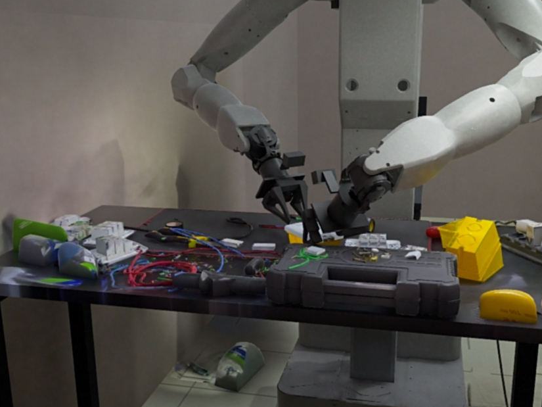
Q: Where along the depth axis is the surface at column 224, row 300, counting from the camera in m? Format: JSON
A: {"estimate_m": 1.11}
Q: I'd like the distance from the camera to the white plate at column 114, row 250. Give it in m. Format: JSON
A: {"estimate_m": 1.32}
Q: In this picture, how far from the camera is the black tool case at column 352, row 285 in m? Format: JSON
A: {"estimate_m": 1.04}
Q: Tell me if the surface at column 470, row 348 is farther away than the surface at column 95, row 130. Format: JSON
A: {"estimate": true}
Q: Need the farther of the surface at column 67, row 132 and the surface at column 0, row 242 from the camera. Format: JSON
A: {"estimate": "surface at column 67, row 132"}
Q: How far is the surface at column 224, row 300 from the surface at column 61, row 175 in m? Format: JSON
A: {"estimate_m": 0.70}
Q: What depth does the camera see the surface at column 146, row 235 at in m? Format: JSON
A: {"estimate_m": 1.45}
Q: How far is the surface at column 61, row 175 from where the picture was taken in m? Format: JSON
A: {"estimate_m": 1.60}
